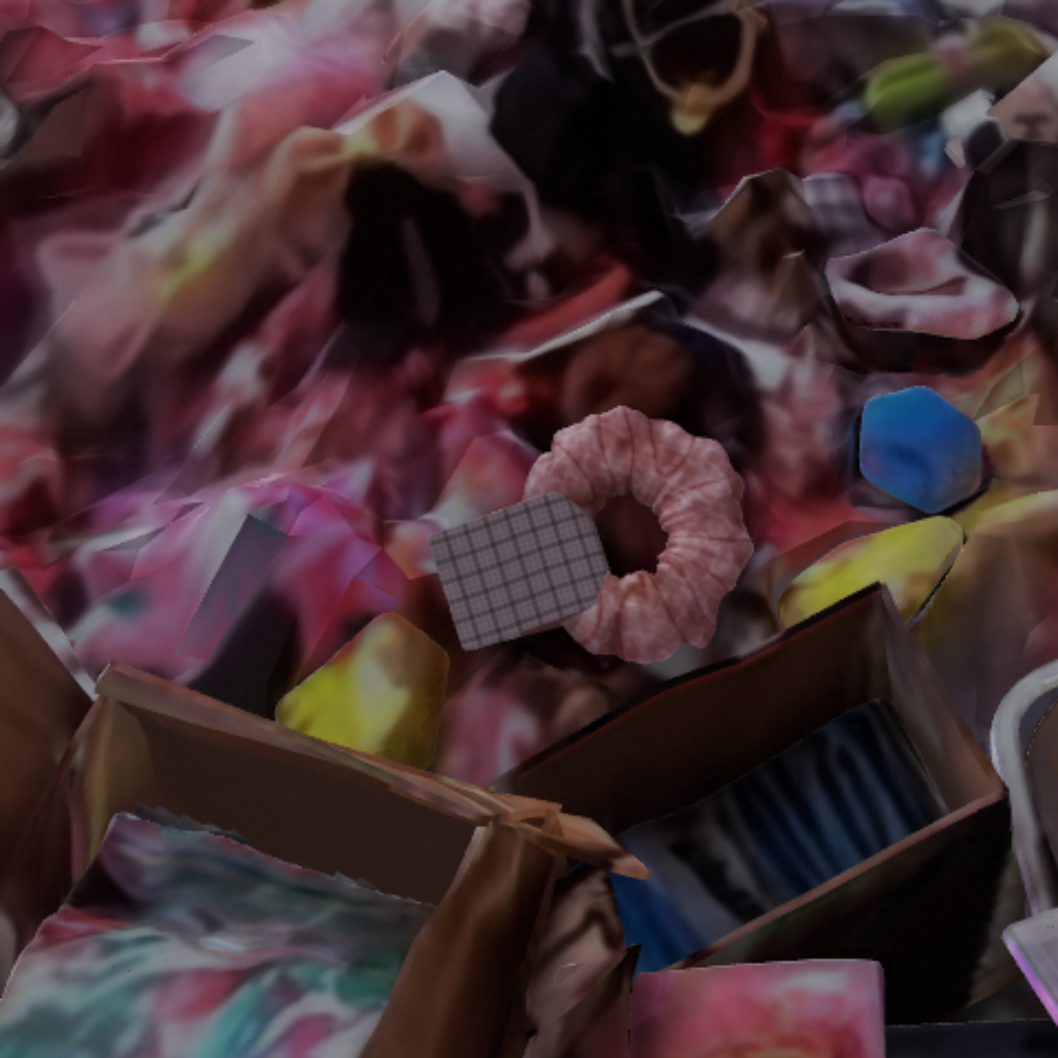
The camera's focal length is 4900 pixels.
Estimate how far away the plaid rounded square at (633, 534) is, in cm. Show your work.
Actual size: about 10.2 cm
Endpoints: (445, 594), (740, 501)
Size in the image = sqrt((740 - 445)^2 + (594 - 501)^2) = 309 px
Distance = focal length * actual size / size in the image = 4900 * 10.2 / 309 = 161.7 cm
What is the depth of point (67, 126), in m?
1.67
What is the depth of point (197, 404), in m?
1.68
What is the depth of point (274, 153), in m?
1.64
